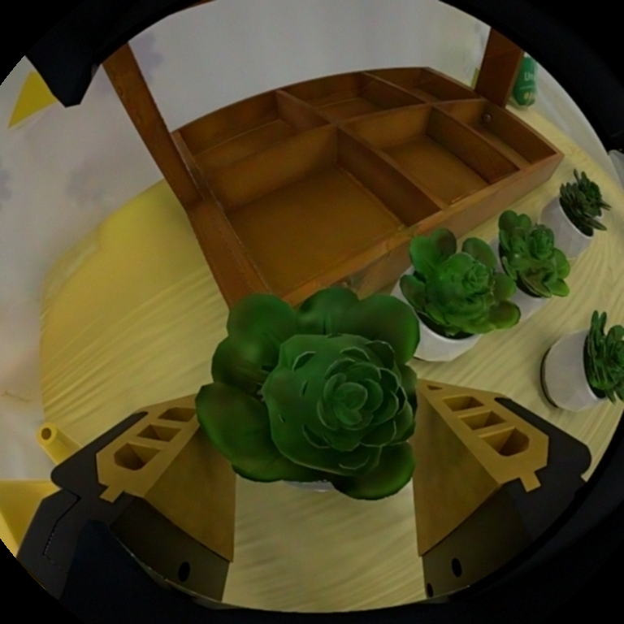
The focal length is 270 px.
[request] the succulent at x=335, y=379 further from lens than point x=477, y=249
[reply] Nope.
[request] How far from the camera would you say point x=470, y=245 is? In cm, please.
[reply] 12.2 cm.
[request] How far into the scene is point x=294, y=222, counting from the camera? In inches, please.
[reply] 7.8 in.
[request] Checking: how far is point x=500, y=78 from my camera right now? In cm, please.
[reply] 18.1 cm.
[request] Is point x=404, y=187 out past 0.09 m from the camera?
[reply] Yep.
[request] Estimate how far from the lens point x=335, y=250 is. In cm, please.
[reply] 18.6 cm.
